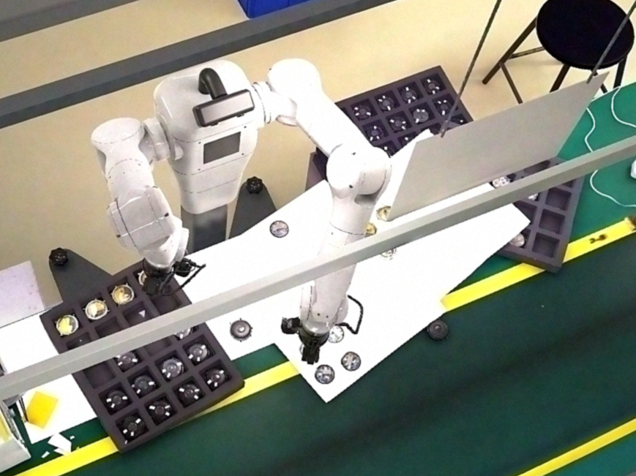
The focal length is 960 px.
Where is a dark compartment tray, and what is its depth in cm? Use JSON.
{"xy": [99, 382], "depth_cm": 228.9}
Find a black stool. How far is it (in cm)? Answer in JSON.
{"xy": [575, 24], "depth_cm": 337.2}
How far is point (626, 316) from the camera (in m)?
2.479
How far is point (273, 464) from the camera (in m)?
2.244
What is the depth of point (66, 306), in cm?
234.4
